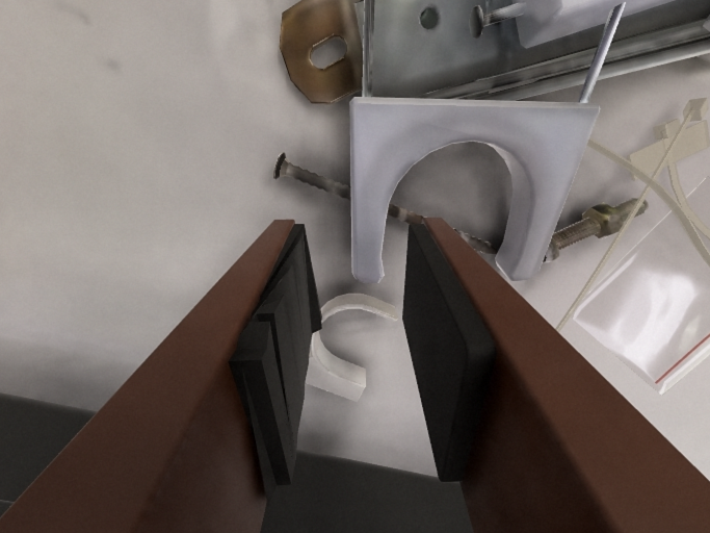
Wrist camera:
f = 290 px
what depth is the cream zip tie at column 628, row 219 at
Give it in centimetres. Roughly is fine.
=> 8 cm
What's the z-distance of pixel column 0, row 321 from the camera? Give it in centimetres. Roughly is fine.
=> 11 cm
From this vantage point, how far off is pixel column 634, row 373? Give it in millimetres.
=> 110 mm
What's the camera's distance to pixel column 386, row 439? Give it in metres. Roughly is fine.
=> 0.12 m
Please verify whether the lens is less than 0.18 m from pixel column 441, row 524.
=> yes
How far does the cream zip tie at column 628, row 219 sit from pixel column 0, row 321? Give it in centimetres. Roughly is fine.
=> 20 cm
